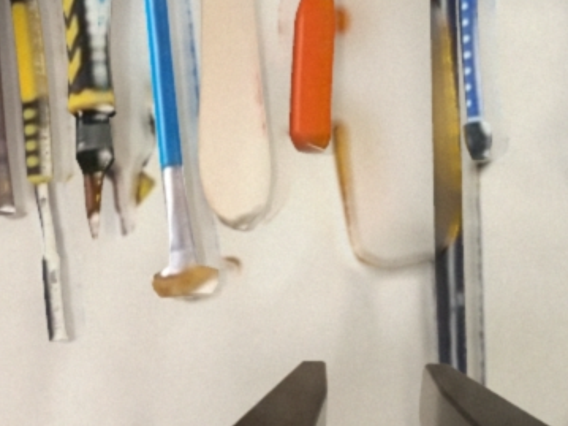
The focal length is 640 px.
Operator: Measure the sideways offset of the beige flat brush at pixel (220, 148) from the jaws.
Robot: Left by 38 mm
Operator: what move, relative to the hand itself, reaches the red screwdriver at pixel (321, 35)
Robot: Left by 7 mm / up by 58 mm / forward by 109 mm
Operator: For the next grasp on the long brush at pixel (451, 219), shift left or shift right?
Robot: Right
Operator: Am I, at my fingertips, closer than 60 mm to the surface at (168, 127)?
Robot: No
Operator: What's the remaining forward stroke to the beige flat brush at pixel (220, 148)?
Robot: 96 mm
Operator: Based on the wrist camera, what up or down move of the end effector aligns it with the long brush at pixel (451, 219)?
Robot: Up by 8 mm
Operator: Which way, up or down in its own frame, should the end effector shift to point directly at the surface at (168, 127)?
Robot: Up
